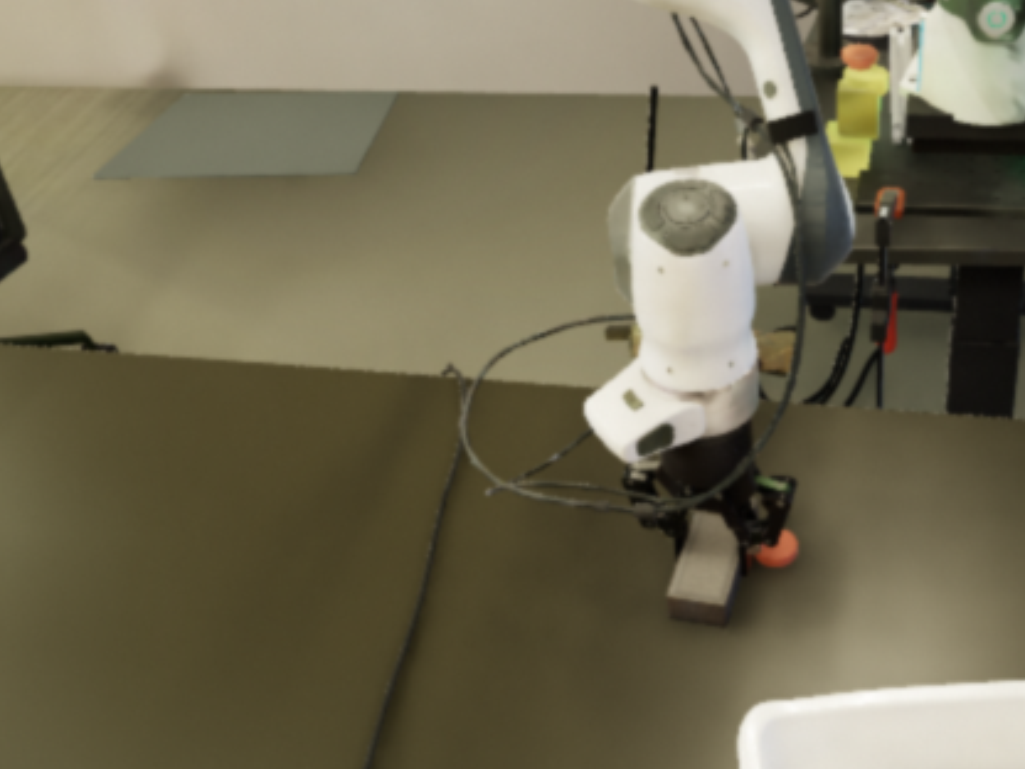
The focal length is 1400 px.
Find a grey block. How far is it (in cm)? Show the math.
Location: (713, 587)
Edges: (677, 561), (741, 581)
Apparent span = √((741 − 677)² + (581 − 561)²) = 67 px
Physical span ≈ 5.5 cm
Distance = focal length × physical span / apparent span = 1400 × 5.5 / 67 = 114.9 cm
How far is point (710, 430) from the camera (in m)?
1.030
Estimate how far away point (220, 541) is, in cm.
127.3
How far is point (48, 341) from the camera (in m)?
2.631
